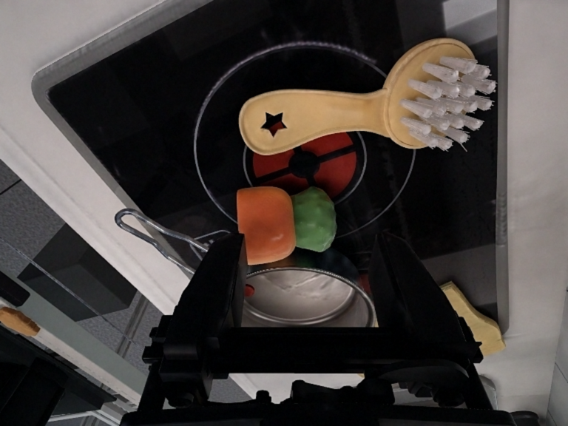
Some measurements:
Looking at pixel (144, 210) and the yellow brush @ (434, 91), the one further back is pixel (144, 210).
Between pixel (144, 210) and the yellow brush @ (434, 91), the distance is 15.5 cm.
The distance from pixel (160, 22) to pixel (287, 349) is 12.8 cm.
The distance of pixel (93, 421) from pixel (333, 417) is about 68.0 cm.
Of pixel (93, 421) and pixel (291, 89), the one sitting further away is pixel (93, 421).
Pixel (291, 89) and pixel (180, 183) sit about 7.7 cm from each other.
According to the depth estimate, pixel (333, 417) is 7.6 cm from the camera.
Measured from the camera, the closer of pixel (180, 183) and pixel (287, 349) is pixel (287, 349).
